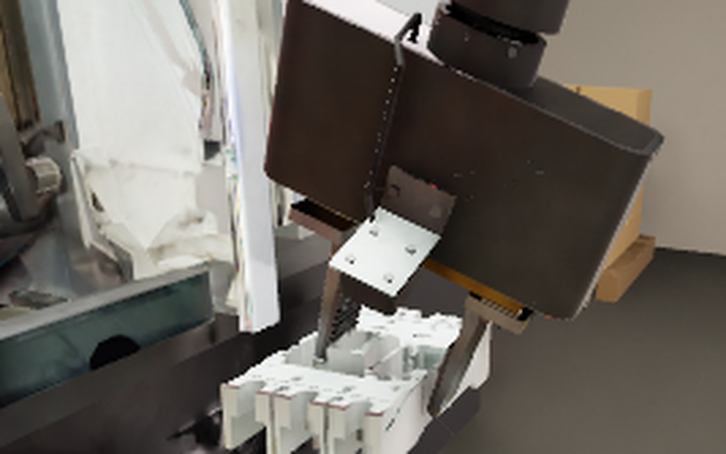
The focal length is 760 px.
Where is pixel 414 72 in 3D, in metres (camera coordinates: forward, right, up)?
(0.283, 0.021, 0.054)

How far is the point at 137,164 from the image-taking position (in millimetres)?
1166

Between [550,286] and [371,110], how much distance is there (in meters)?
0.09

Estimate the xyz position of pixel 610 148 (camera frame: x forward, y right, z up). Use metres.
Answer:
(0.253, 0.084, 0.027)

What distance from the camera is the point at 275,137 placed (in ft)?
1.06

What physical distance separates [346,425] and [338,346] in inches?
1.91

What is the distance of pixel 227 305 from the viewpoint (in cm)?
114.4

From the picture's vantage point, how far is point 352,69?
0.971 ft

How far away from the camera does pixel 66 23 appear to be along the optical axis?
1143 mm

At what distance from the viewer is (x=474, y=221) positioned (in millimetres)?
289

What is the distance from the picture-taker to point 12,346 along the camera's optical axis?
2.786 feet

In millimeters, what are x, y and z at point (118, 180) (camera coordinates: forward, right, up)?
(1190, -320, 55)

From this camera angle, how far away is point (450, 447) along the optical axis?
219.6cm

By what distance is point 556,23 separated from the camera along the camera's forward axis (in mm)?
269

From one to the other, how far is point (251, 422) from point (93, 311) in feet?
2.04
